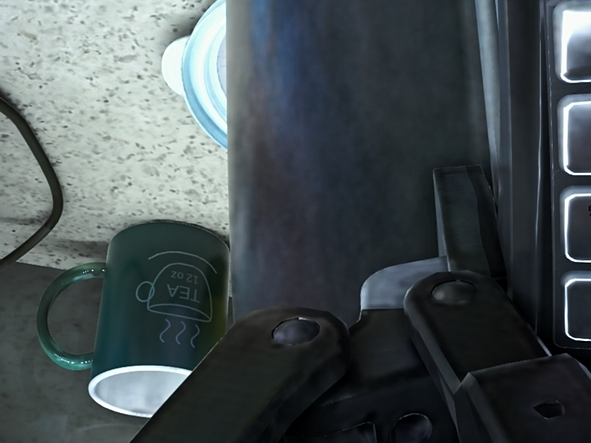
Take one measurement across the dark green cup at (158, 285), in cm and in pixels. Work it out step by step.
Actual size ~ 11.9 cm
Edges: (83, 369), (207, 231)
Size in the image = sqrt((207 - 83)**2 + (369 - 231)**2) = 186 px
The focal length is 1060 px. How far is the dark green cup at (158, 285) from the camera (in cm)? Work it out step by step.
Distance = focal length * actual size / size in the image = 1060 * 11.9 / 186 = 67.8 cm
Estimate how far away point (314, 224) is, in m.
0.192
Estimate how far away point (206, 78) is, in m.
0.576
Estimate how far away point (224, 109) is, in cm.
60.3
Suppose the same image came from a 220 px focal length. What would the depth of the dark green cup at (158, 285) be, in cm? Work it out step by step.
Distance = focal length * actual size / size in the image = 220 * 11.9 / 186 = 14.1 cm
